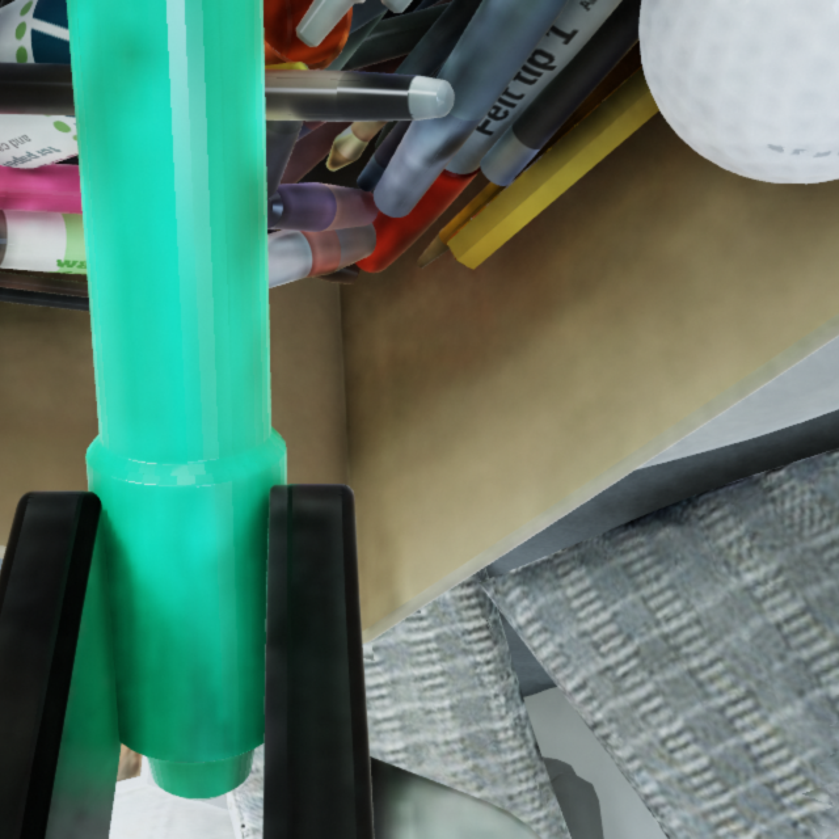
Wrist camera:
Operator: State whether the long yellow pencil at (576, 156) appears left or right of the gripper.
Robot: right
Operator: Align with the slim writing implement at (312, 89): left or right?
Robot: Right, I think.
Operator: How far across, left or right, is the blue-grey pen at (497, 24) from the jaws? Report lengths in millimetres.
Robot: It comes to 38 millimetres to the right.
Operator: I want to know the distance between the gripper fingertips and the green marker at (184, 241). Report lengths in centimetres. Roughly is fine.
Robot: roughly 3 centimetres
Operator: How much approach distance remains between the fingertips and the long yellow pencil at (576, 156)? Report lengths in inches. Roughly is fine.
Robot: 4 inches from the fingertips.
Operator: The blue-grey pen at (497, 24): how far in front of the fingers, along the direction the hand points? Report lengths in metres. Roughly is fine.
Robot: Estimated 0.10 metres.
